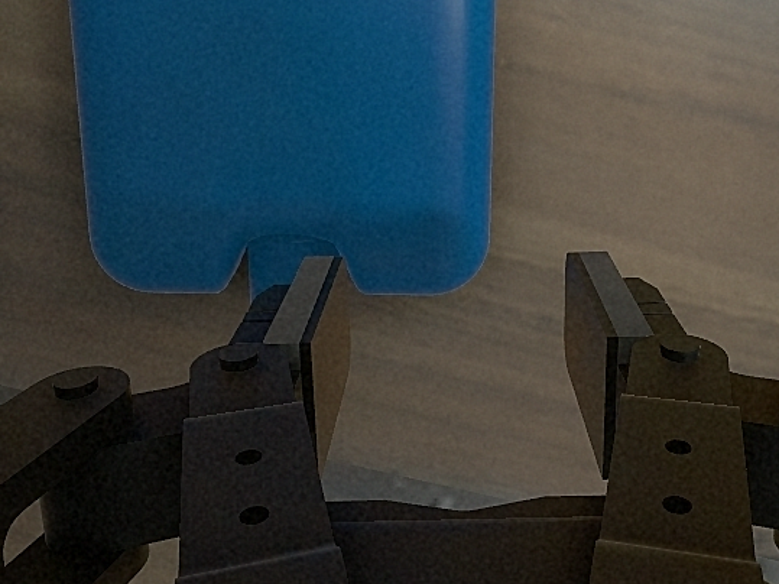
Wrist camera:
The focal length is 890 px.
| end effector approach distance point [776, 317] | 65mm |
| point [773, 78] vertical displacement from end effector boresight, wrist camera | Up by 31mm |
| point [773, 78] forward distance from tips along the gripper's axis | 65mm |
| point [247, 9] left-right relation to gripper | Left |
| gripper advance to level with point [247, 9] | 40mm |
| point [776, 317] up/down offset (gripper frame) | Down by 30mm |
